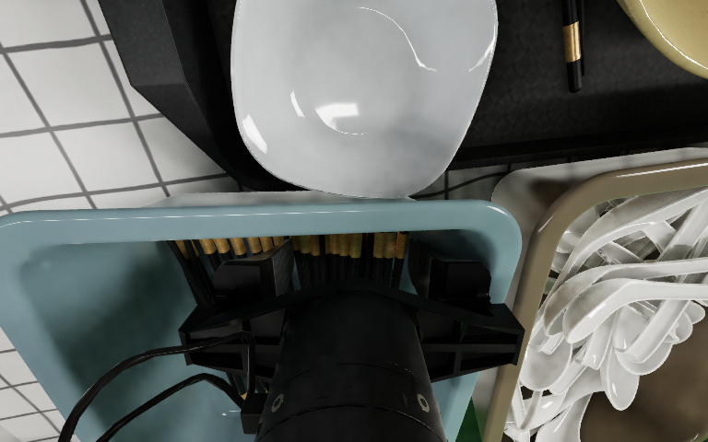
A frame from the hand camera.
| tool-frame planar TCP move to the chopstick at [580, 19] | Right by 5 in, then up by 6 in. |
| the spot at pixel [662, 102] distance (gripper tips) | 9 in. |
| the spot at pixel [505, 175] lateral side vs the fingertips | Right. |
| EE-frame vertical error the spot at pixel [539, 146] | Up by 3 in. |
| the spot at pixel [539, 146] left-right relation to gripper | Right. |
| fingertip plane to the spot at pixel [505, 175] | 1 in. |
| EE-frame vertical error the spot at pixel [505, 175] | Up by 2 in. |
